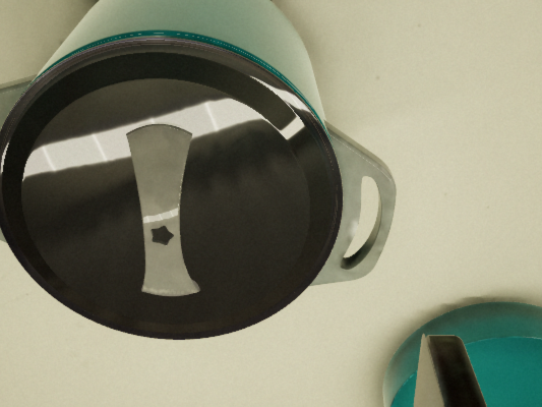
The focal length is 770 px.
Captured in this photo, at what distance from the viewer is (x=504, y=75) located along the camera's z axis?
317 mm

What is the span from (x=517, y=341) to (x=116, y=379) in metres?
0.208

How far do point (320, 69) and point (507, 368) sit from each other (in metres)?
0.192

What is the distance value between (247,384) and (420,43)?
202mm

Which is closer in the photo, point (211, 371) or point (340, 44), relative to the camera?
point (340, 44)

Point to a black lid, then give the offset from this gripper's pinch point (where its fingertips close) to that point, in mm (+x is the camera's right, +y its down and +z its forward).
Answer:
(183,162), offset (-12, -38, 64)

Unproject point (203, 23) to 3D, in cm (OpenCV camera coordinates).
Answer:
(-2.0, -5.4, 23.2)

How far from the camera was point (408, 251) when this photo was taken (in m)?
0.364

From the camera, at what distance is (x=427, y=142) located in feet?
1.094

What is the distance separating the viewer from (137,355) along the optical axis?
39.8cm

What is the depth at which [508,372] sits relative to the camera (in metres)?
0.400

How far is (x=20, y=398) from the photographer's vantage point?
1.360 ft

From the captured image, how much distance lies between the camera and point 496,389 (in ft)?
1.334

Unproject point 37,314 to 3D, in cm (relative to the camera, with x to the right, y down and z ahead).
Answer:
(-11.8, 5.6, 38.3)

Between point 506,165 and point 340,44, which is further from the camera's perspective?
point 506,165

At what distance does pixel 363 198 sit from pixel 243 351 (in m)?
0.108

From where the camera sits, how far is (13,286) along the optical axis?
1.227ft

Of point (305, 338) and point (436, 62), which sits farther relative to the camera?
point (305, 338)
